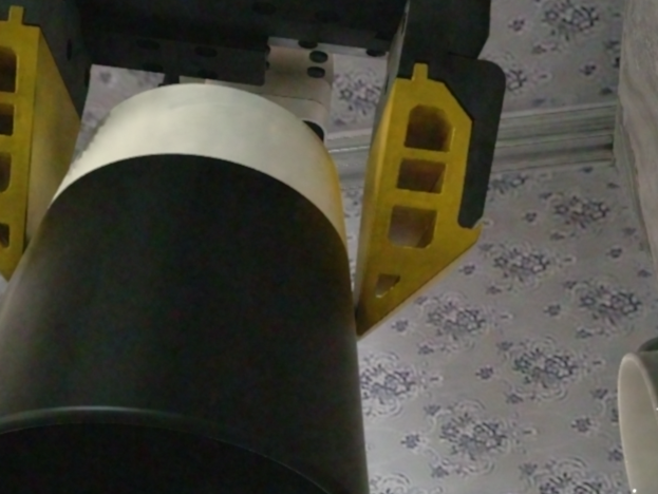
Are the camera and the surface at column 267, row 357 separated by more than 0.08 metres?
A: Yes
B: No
A
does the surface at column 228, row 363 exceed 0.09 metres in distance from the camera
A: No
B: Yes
B
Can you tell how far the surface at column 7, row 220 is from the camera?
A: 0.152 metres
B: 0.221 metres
B
